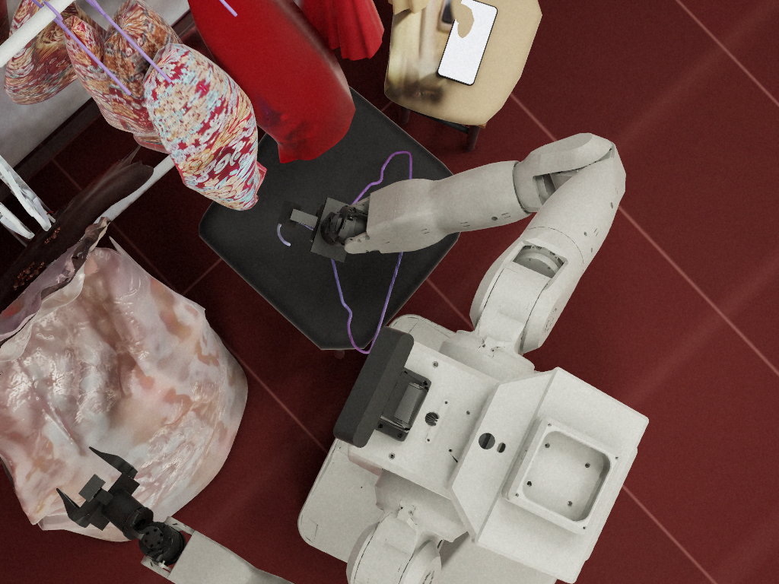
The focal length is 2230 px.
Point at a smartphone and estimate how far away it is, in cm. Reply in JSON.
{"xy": [461, 55], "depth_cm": 426.2}
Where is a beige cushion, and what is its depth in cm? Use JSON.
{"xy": [520, 23], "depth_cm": 428.6}
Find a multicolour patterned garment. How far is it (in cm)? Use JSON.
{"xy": [207, 143], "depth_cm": 354.9}
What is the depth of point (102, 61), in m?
3.398
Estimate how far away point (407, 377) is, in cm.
314.9
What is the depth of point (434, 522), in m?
3.266
